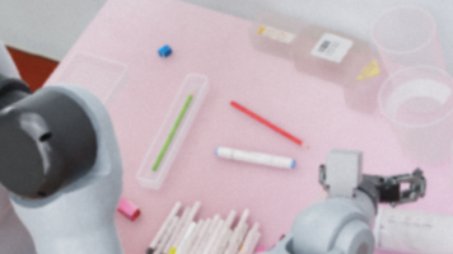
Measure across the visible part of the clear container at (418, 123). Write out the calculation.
Real size ≈ 12.9 cm
Endpoints: (418, 78), (418, 162)
Size in pixels = 162 - 78 = 84 px
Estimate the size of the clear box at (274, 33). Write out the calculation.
Real size ≈ 7.2 cm
Endpoints: (268, 55), (281, 14)
Size in pixels = sqrt((281 - 268)^2 + (55 - 14)^2) = 43 px
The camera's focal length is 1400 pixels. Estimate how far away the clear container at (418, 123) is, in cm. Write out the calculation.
Distance from the camera = focal length * real size / size in pixels = 1400 * 12.9 / 84 = 215.0 cm
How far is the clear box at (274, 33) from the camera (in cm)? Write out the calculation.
Distance from the camera = focal length * real size / size in pixels = 1400 * 7.2 / 43 = 234.4 cm
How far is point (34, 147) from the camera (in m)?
1.394
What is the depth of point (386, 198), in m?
1.861
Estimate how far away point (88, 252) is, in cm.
144.9
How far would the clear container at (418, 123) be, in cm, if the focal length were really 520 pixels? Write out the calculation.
Distance from the camera = focal length * real size / size in pixels = 520 * 12.9 / 84 = 79.9 cm
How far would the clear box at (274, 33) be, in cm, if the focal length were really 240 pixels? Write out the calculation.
Distance from the camera = focal length * real size / size in pixels = 240 * 7.2 / 43 = 40.2 cm
